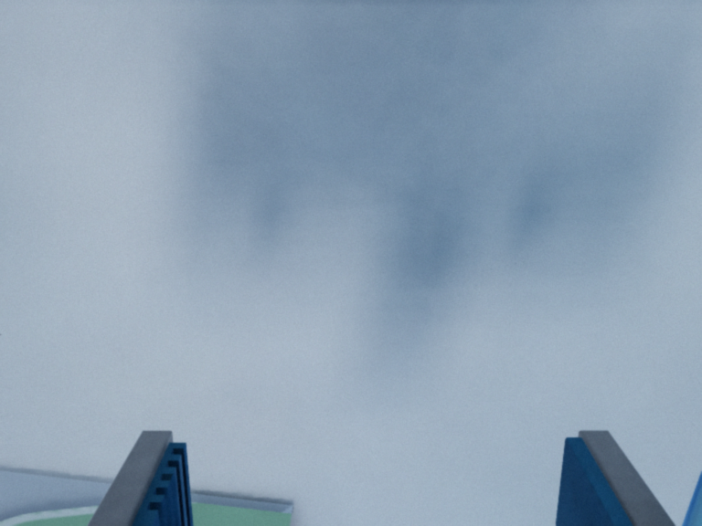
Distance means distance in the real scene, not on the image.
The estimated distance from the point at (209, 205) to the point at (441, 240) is 81 millimetres.
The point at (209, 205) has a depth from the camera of 233 millimetres.
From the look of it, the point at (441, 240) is 239 millimetres from the camera.
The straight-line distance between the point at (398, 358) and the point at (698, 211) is 118 millimetres.
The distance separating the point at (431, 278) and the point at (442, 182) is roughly 35 millimetres.
